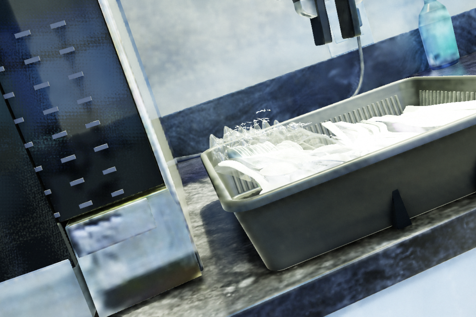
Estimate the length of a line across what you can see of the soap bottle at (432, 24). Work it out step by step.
Physical size ≈ 7.3 cm
Edge pixels: (418, 28), (451, 20)
Apparent size = √((451 - 418)² + (28 - 20)²) = 34 px
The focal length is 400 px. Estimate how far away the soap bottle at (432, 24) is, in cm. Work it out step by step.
Depth = focal length × physical size / apparent size = 400 × 7.3 / 34 = 85.9 cm
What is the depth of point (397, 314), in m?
0.332
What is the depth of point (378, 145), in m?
0.416
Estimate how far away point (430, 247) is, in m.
0.317
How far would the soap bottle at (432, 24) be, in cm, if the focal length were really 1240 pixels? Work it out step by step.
Depth = focal length × physical size / apparent size = 1240 × 7.3 / 34 = 266.2 cm
